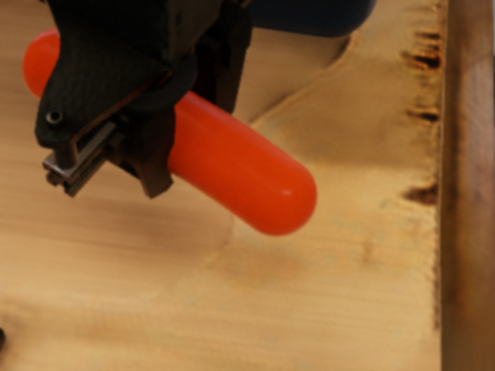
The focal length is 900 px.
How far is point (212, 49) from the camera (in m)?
0.272
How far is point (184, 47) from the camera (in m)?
0.246
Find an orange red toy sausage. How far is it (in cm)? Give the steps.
Pixel: (256, 168)
Endpoints: (215, 202), (260, 135)
Apparent size = sqrt((260 - 215)^2 + (202 - 135)^2) = 81 px
Actual size: about 2.5 cm
Distance from the camera = focal length * actual size / apparent size = 900 * 2.5 / 81 = 27.8 cm
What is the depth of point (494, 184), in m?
0.389
